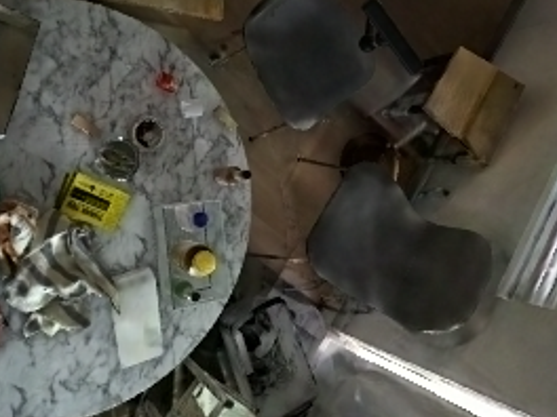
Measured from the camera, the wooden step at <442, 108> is eight feet away.
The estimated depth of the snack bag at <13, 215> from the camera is four feet.
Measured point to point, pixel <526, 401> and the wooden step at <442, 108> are four feet apart.
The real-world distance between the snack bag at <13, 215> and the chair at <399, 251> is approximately five feet.
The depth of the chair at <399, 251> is seven feet.
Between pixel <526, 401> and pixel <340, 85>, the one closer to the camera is pixel <526, 401>.
